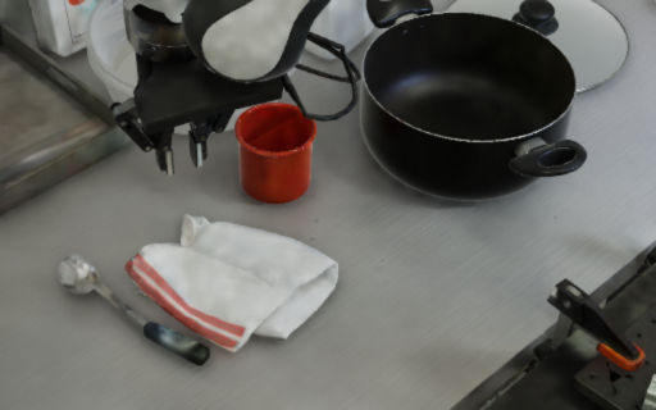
Is the camera more than 200 cm away from the red striped white towel at (210, 297)? Answer yes or no. No.
How far off is the spot at pixel (24, 65) from whoever took this picture (cm)? 165 cm from the camera.
hey which is further back, the black pot at (486, 98) or the spot at pixel (332, 327) It would be the black pot at (486, 98).
What is the true 3D distance from the red mug at (263, 158) to the black pot at (486, 98) (cm)? They're about 34 cm apart.
Less than 200 cm between the lens and the spot at pixel (408, 249)? Answer yes or no. Yes.
Range to the utensil at (76, 269) (cm)? About 134 cm from the camera.
What's the range from the camera to the red mug at (263, 158) (cm)? The depth is 144 cm.
